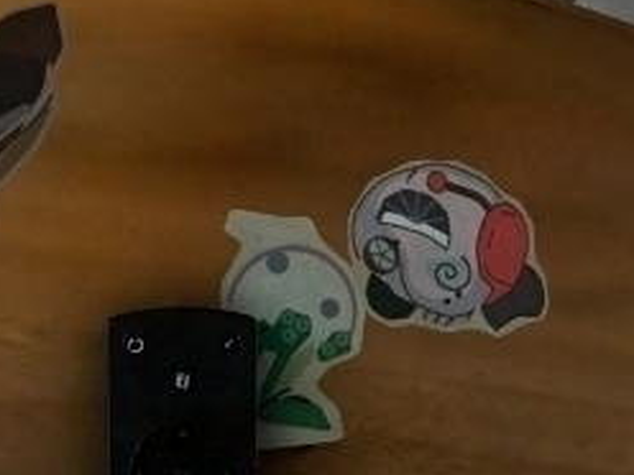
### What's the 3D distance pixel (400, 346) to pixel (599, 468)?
81 millimeters

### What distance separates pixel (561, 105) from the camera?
200 millimeters

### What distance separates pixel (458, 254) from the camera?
189 millimeters

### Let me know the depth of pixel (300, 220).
181 millimeters

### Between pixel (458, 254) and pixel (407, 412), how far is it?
46 millimeters

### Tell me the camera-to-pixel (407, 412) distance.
183 millimeters

